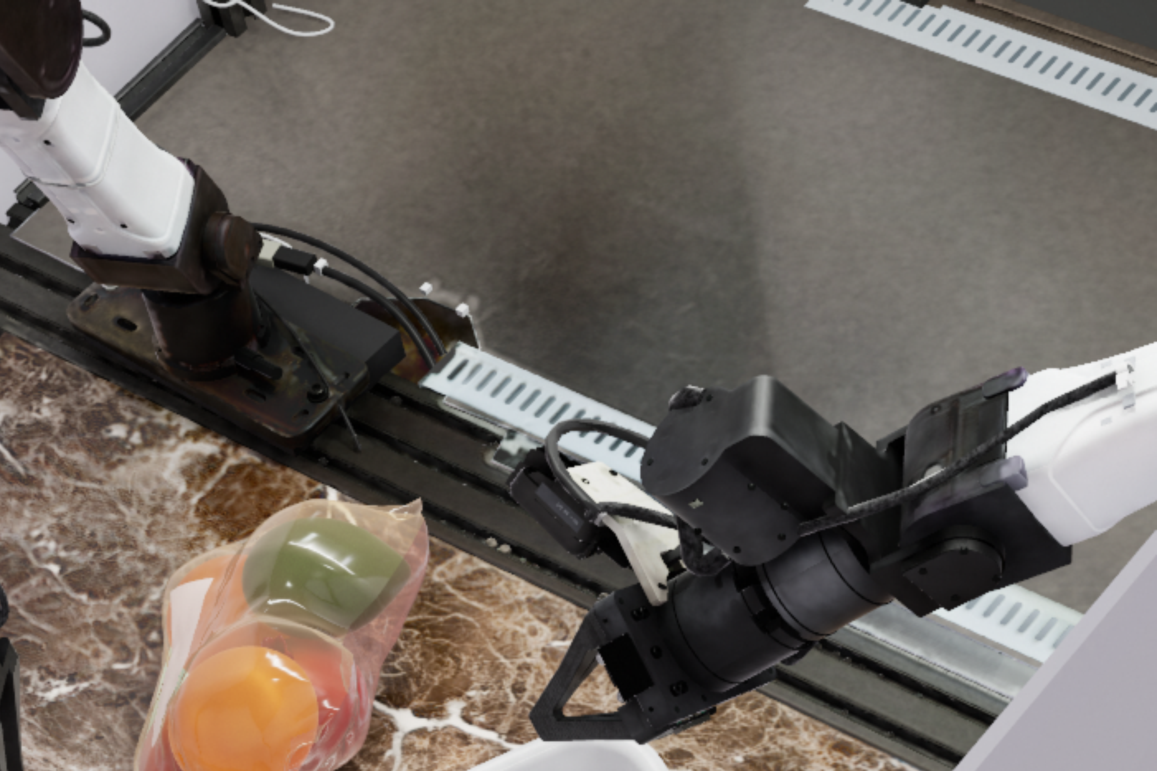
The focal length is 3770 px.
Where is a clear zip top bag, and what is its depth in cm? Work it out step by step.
Pixel: (368, 575)
Edge pixels: (160, 673), (369, 720)
Apparent size = sqrt((369 - 160)**2 + (720 - 673)**2) = 214 px
Actual size ~ 11.6 cm
Distance = focal length * actual size / apparent size = 3770 * 11.6 / 214 = 204.4 cm
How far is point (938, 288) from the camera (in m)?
2.184
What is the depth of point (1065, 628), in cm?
200.0
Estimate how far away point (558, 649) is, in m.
2.070
